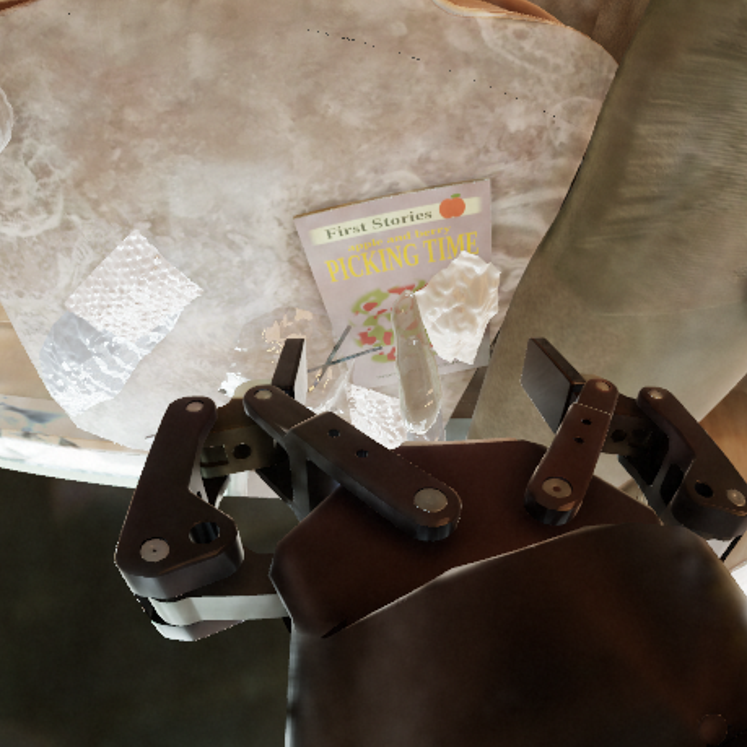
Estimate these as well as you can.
gripper axis vs pixel [308, 283]: inside 0.04 m? Write 1 for yes and 0 for no. 0
What's the fingertip-to-target distance if the target is pixel [72, 184]? 0.295 m.
Tell me whether the jaws would still fall short of pixel [651, 339] once pushed 0.04 m along their axis. Write 1 for yes and 0 for no. 1
Along the gripper's forward direction, how far do the fingertips have left to pixel [308, 283]? 0.201 m.
